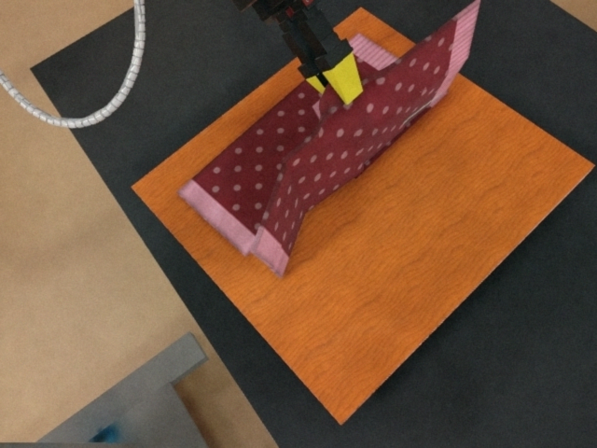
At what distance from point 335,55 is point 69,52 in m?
0.585

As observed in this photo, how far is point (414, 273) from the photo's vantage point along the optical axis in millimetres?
511

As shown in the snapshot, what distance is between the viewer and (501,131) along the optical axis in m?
0.569

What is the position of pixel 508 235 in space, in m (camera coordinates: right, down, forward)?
(0.222, 0.012, 0.517)

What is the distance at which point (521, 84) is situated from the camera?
2.245 feet

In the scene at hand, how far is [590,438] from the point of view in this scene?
1.641 feet

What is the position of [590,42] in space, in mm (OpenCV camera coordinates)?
(417, -260, 701)

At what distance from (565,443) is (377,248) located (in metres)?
0.274

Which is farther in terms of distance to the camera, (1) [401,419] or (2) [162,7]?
(2) [162,7]

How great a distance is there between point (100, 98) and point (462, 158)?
54.1 cm

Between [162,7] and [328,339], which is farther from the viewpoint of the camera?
[162,7]

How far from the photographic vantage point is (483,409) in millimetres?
521

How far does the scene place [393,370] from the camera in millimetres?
474

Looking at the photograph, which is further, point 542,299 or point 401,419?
point 542,299

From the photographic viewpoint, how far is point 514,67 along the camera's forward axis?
697mm

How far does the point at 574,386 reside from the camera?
1.710ft

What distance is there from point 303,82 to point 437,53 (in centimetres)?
19.4
